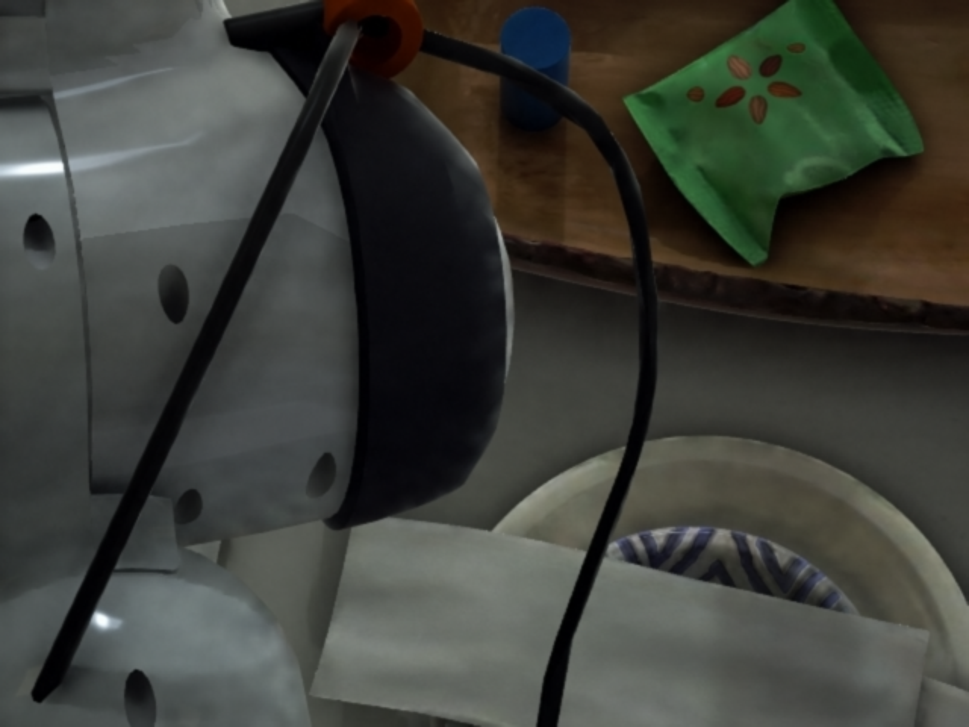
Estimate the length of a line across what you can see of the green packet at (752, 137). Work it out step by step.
Actual size ≈ 10.4 cm
Edge pixels: (679, 189), (872, 54)
Size in the image = sqrt((872 - 679)^2 + (189 - 54)^2) = 236 px
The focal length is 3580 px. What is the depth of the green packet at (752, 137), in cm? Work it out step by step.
Depth = focal length * actual size / size in the image = 3580 * 10.4 / 236 = 157.8 cm
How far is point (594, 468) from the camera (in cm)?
146.9
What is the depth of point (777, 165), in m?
1.50
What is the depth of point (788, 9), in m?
1.53
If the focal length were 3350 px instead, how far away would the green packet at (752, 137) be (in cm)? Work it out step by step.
Depth = focal length * actual size / size in the image = 3350 * 10.4 / 236 = 147.6 cm
